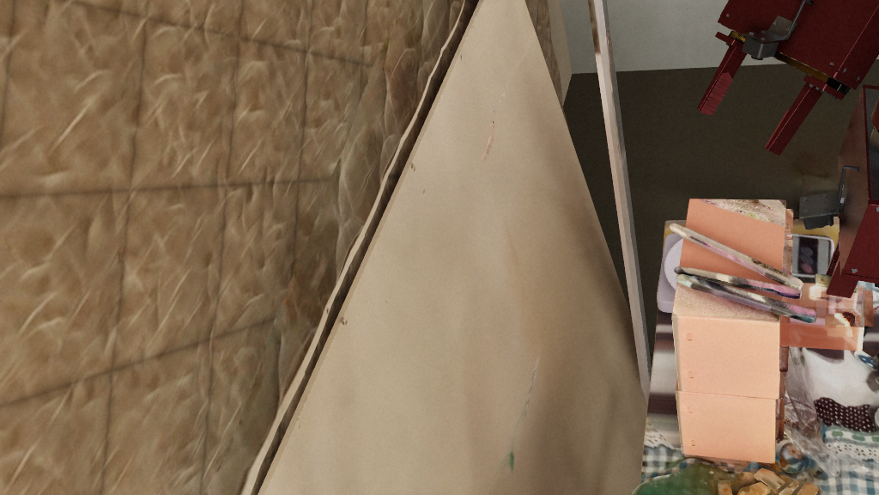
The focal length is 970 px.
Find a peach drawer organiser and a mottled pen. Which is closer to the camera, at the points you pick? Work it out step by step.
Peach drawer organiser: at (733, 424), depth ≈ 105.1 cm
Mottled pen: at (808, 318), depth ≈ 90.9 cm
Depths: 90.9 < 105.1
Closer to the camera: mottled pen
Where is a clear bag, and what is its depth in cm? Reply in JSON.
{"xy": [798, 390], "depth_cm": 110.9}
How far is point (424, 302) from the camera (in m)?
1.092
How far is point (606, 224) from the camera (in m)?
2.493
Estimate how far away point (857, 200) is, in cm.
79.1
